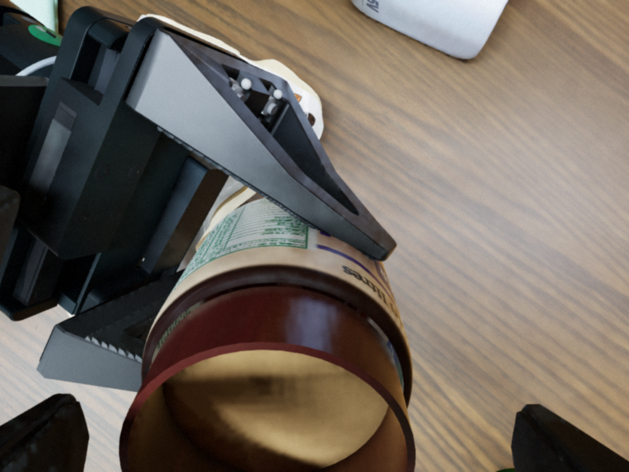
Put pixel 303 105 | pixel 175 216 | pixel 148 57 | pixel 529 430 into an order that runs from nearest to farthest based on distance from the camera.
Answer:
pixel 529 430 < pixel 148 57 < pixel 175 216 < pixel 303 105

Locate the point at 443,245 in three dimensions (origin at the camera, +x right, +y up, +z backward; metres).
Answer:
(0.083, -0.006, -0.304)

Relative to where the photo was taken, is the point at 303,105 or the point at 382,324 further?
the point at 303,105

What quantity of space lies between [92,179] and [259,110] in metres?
0.052

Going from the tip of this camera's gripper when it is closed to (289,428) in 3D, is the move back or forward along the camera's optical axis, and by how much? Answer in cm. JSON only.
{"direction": "forward", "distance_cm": 2.1}

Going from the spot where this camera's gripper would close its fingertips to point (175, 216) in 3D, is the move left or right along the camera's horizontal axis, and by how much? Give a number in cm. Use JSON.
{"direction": "left", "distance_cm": 5.0}

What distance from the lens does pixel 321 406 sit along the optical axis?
11.6 centimetres

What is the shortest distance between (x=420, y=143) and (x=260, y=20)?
135 millimetres

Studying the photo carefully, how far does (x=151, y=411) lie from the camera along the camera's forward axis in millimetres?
108

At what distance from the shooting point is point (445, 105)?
0.986 ft

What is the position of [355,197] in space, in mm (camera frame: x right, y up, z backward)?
(13, 12, -149)

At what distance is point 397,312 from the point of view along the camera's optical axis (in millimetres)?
117

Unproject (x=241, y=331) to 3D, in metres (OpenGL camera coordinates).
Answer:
(-0.013, -0.018, -0.087)

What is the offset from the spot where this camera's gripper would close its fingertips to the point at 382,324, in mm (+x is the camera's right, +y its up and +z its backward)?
(18, 18, -9)

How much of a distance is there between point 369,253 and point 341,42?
225 mm

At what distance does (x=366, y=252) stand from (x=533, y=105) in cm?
22.2

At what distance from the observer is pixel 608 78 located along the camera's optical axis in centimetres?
28.4

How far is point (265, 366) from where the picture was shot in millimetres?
111

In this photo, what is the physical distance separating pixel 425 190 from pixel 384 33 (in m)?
0.105

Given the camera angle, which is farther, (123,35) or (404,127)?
(404,127)

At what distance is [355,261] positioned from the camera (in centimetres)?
11.8

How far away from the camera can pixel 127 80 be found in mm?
116

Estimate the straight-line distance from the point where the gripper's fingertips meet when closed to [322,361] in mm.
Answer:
16

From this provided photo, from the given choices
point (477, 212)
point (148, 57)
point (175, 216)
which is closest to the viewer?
point (148, 57)

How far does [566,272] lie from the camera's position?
292mm
